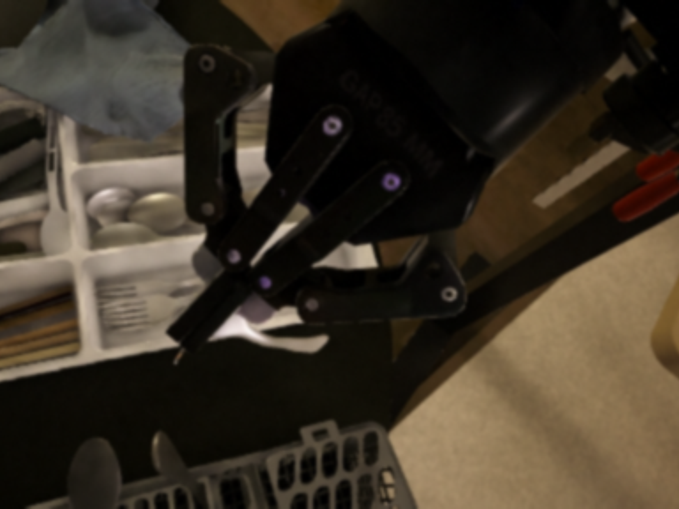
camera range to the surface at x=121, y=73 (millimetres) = 548
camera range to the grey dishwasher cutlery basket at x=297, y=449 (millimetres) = 396
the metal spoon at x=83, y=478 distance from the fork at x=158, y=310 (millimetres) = 221
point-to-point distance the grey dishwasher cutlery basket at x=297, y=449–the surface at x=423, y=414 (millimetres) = 987
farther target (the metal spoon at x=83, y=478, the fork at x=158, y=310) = fork
